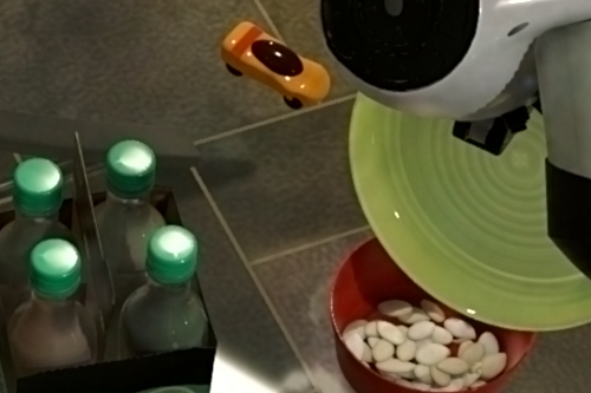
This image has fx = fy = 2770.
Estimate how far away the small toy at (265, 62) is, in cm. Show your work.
Actual size ≈ 7.2 cm
Edges: (224, 39), (324, 96)
Size in the image = √((324 - 224)² + (96 - 39)²) = 115 px
Depth = focal length × actual size / size in the image = 2770 × 7.2 / 115 = 173.4 cm
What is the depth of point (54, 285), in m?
1.42
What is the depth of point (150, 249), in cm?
142.7
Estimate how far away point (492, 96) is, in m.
1.16
